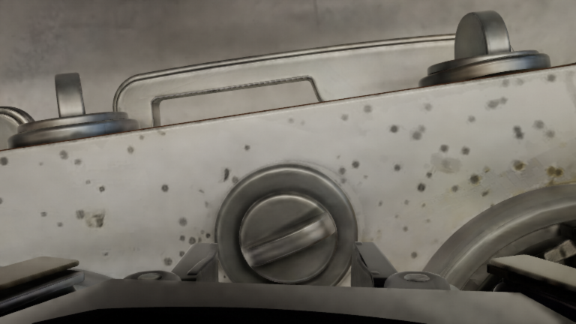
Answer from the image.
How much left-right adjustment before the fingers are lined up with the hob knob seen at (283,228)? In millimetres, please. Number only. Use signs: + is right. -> -1
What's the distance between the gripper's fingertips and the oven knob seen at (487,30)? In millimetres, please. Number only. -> 152
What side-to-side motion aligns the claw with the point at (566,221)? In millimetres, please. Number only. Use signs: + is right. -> 100
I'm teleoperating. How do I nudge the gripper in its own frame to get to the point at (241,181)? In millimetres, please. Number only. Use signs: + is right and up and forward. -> [-16, 19, 58]
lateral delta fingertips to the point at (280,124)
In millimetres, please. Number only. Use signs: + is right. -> -2
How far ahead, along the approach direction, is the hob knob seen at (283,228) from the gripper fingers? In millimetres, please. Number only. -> 51
